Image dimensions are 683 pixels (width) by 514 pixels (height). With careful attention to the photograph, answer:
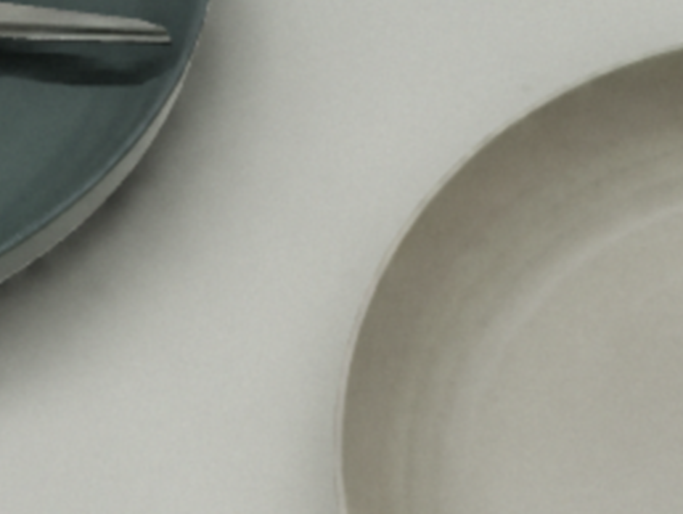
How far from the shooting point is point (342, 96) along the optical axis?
0.515 m

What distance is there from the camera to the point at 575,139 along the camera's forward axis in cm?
46.9

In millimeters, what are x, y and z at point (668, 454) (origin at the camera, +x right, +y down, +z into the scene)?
(83, 50, 429)

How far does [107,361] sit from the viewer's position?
0.467 meters

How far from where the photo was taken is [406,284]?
1.449 ft

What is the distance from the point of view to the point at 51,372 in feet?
1.532

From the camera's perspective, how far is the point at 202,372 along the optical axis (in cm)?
46.3

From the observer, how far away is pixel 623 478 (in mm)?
426

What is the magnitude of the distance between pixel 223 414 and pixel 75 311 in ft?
0.180

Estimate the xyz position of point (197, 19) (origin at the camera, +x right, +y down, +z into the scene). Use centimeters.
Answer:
(-4.0, -6.6, 48.6)

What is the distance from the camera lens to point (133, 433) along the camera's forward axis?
0.454m

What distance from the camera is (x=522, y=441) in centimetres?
43.6

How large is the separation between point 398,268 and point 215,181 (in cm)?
8.4

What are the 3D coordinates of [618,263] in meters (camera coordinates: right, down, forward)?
(0.076, 0.002, 0.466)
